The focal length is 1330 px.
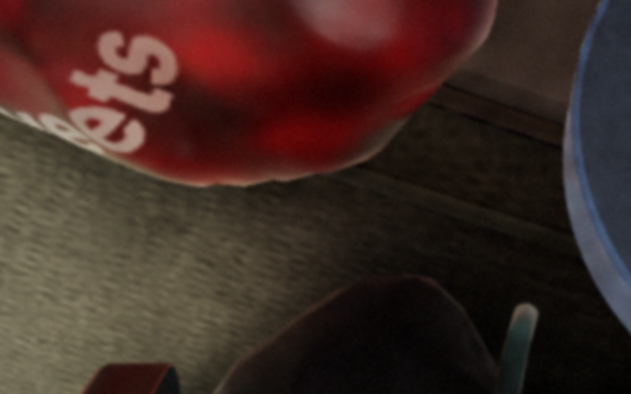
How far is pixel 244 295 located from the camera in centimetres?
32.3

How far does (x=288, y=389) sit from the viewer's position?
27.0cm

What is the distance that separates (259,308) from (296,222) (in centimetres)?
2.6

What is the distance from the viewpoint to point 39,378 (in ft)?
1.121

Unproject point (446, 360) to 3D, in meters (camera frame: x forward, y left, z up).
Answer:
(0.261, -0.026, -0.032)

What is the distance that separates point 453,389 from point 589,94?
63 mm

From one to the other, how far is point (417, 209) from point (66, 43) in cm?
11.0

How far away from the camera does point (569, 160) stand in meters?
0.246

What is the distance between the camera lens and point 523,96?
31.4cm

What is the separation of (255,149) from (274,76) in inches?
0.89

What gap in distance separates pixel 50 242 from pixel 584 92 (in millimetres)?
140

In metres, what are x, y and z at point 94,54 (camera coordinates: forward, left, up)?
(0.230, 0.037, 0.024)

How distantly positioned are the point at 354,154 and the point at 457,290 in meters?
0.067

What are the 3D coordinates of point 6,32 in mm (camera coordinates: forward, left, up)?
(231, 51, 27)

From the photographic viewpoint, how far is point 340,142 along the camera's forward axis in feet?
0.829

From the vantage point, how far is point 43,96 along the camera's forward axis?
0.800 feet

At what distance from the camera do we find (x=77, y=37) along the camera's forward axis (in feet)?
0.744

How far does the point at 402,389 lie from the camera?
0.259 meters
